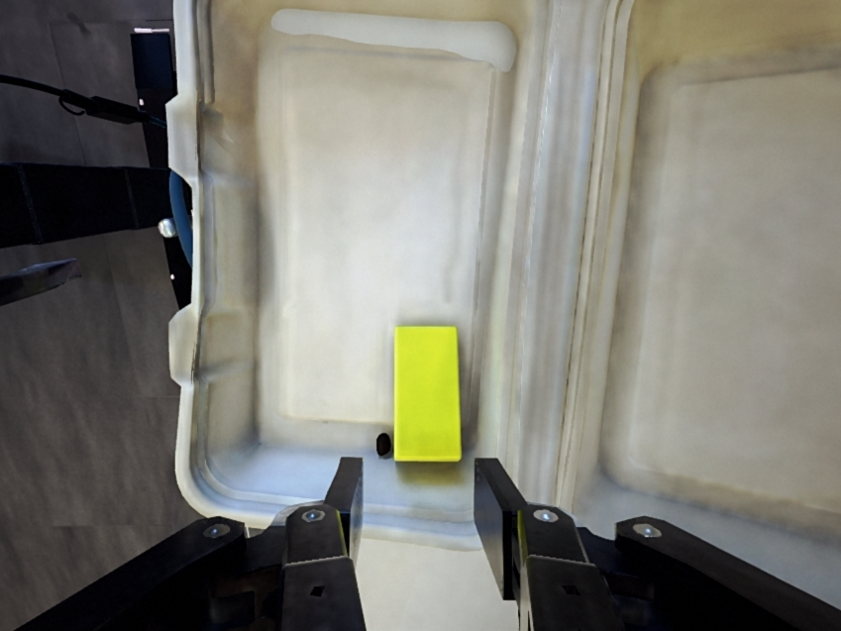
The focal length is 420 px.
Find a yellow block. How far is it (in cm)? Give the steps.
Pixel: (433, 387)
Edges: (427, 326), (427, 460)
Size in the image = 460 - 326 = 134 px
Actual size: about 5.9 cm
Depth = focal length * actual size / size in the image = 420 * 5.9 / 134 = 18.5 cm
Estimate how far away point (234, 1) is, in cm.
16.8
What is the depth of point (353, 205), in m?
0.190
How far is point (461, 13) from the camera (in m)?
0.173
